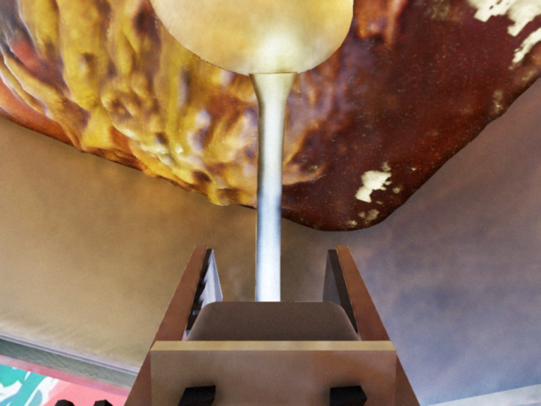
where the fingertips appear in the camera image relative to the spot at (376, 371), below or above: above
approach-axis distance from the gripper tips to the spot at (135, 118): 2.5 inches
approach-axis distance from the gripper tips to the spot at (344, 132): 2.8 inches
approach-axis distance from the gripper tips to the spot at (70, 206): 3.0 inches
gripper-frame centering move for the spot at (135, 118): left 2.6 inches, up 1.7 inches
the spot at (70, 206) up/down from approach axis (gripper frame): down 0.6 inches
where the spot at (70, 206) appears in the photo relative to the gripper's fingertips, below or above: above
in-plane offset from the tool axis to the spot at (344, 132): right 1.5 inches, up 1.3 inches
